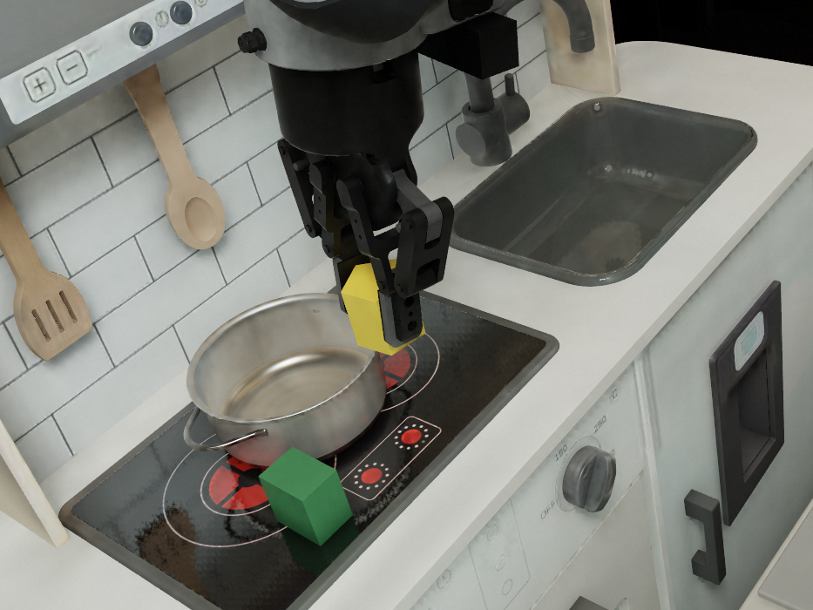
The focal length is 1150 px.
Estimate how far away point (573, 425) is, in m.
0.721
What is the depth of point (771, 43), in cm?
227.6
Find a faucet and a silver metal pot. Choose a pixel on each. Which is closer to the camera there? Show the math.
Faucet: pixel (504, 118), depth ~ 96.4 cm
Silver metal pot: pixel (286, 350), depth ~ 78.3 cm
Depths: 78.3 < 96.4
Closer to the camera: silver metal pot
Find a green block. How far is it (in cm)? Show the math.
Pixel: (294, 487)
Opposite edges: (274, 461), (338, 528)
Apparent size = sqrt((338 - 274)**2 + (528 - 461)**2) = 93 px
Real size ~ 5.3 cm
Depth = focal length * real size / apparent size = 1150 * 5.3 / 93 = 65.5 cm
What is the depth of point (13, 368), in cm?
70.2
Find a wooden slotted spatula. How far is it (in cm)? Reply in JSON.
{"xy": [58, 299], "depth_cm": 68.9}
